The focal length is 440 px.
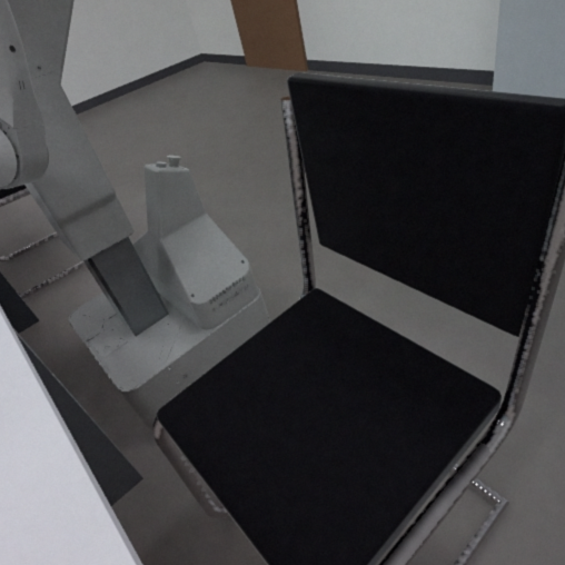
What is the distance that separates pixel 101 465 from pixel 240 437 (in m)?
0.60

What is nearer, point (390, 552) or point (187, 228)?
point (390, 552)

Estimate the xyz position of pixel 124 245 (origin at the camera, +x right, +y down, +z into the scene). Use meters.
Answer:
(-0.432, -0.102, 1.203)

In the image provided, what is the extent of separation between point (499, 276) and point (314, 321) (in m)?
0.38

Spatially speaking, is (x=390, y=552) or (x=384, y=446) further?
(x=384, y=446)

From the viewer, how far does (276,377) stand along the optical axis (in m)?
0.80

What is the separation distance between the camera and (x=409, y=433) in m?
0.66

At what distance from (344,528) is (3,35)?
2.809 feet

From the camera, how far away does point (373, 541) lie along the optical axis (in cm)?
56.5

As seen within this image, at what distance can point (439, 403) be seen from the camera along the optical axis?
687 mm

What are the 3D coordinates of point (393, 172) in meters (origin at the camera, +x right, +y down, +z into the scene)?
(0.162, -0.161, 0.636)

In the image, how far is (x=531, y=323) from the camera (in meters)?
0.56

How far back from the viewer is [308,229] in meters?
0.88

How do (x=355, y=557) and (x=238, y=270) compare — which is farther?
(x=238, y=270)

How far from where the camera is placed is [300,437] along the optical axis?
695 mm

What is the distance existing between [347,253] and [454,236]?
0.26m

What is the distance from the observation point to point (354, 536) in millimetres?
573
